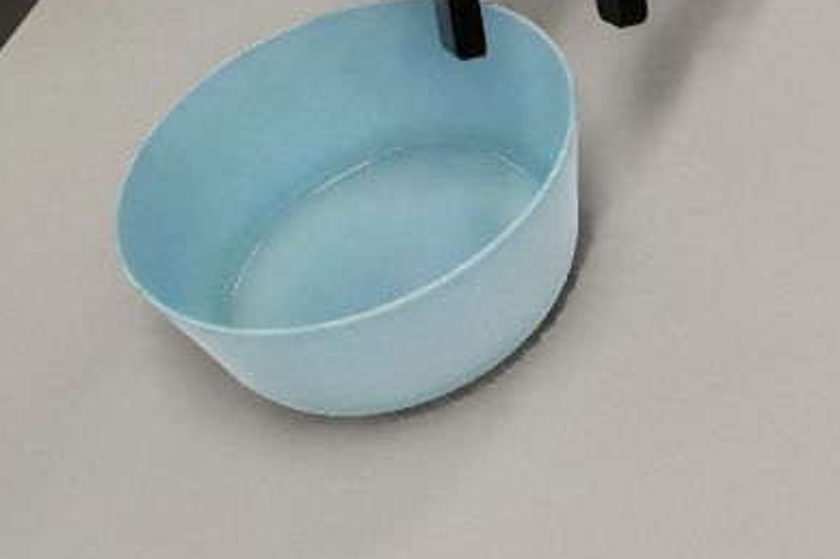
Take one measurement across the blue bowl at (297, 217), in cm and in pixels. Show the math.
True size ≈ 11.9 cm
Opposite edges: (115, 205), (578, 205)
Size in pixels = 578 − 115 = 463 px
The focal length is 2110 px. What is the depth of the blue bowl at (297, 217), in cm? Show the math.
Distance = focal length × true size ÷ size in pixels = 2110 × 11.9 ÷ 463 = 54.2 cm
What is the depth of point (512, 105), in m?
0.550
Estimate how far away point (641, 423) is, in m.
0.492
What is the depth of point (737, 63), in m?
0.572
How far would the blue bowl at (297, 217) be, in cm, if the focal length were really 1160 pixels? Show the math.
Distance = focal length × true size ÷ size in pixels = 1160 × 11.9 ÷ 463 = 29.8 cm
